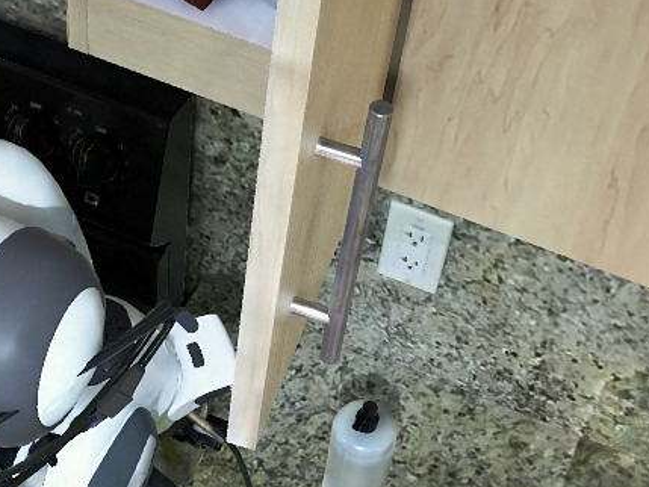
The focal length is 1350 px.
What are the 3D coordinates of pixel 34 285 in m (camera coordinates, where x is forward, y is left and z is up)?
(0.597, 0.127, -0.018)

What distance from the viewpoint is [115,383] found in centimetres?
69.9

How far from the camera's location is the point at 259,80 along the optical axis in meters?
0.969

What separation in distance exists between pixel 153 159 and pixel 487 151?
1.755ft

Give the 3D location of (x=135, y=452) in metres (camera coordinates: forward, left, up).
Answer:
(0.986, 0.137, -0.152)

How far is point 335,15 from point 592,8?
24.5 centimetres

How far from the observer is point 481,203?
93.5 cm

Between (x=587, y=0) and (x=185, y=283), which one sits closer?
(x=587, y=0)

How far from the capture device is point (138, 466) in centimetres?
99.6

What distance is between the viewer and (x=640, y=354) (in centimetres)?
142.2

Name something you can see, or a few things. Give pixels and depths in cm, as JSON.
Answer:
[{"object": "range knob", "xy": [86, 153], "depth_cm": 134.4}, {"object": "soap dispenser", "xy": [365, 483], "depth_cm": 134.3}, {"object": "cabinet door", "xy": [306, 171], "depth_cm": 66.3}]

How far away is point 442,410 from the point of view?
1.556 m

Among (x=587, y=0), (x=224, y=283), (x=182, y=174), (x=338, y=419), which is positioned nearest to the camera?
(x=587, y=0)

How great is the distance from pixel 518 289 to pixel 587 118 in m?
0.594

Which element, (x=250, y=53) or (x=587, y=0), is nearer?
(x=587, y=0)

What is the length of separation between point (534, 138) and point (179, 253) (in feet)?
2.381

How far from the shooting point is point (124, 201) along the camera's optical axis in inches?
54.87

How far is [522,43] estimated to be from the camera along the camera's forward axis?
0.827 meters
